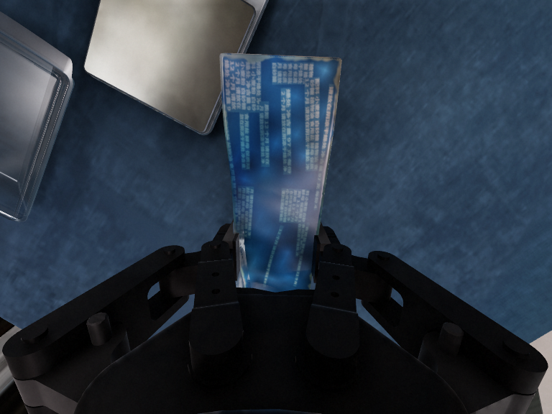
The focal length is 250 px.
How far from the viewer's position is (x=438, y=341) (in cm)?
7.2

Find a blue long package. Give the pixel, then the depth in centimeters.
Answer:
(279,204), 12.3 centimeters

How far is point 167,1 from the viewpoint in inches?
6.84

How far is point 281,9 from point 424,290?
0.212 meters

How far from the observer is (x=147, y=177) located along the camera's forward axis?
0.768 feet

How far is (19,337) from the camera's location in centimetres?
6.4

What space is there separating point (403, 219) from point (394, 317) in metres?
0.170

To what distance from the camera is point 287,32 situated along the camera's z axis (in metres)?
0.195

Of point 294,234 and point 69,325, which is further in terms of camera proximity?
point 294,234

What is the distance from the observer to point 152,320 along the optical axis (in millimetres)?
94

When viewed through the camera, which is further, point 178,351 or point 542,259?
point 542,259

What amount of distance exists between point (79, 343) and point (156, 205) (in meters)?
0.189

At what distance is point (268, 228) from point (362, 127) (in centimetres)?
14.5

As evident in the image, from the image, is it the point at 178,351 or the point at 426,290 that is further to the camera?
the point at 426,290

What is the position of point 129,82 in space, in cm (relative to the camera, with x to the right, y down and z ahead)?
(-11.1, -9.5, 19.1)

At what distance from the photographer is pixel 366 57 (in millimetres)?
201

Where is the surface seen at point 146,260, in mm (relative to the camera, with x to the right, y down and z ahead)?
(-51, 21, 99)

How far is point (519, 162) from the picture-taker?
229 mm
